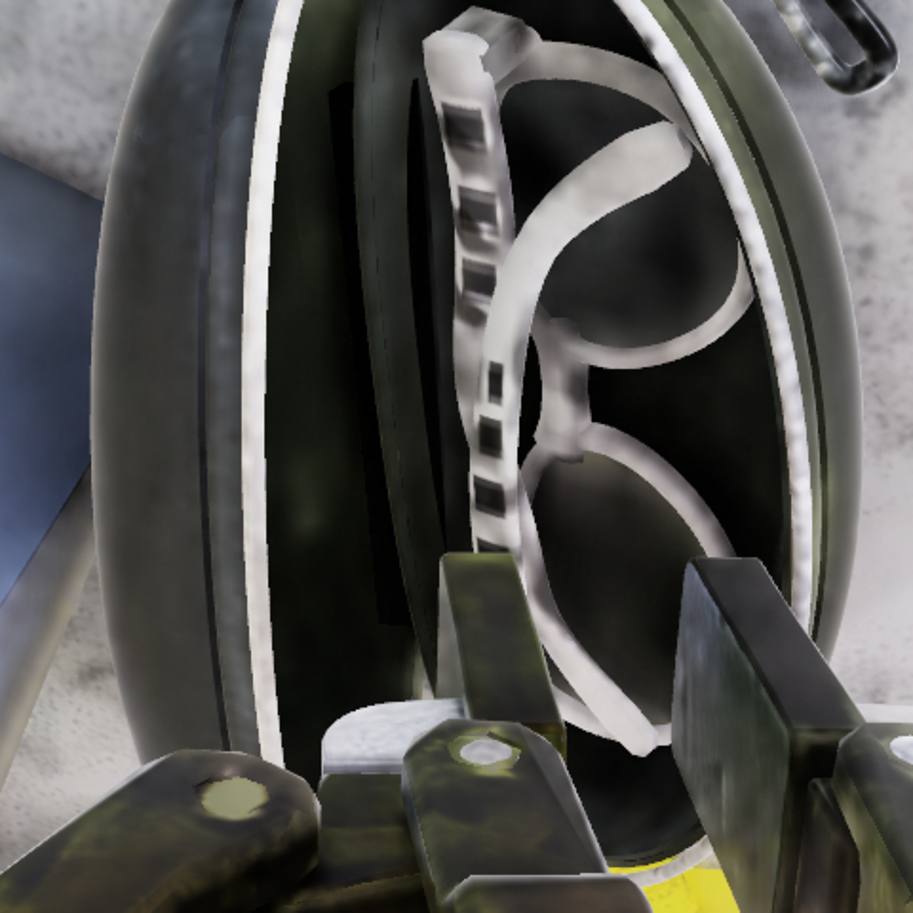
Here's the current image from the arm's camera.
Robot, how far are your fingertips from pixel (194, 69)? -> about 7.7 cm
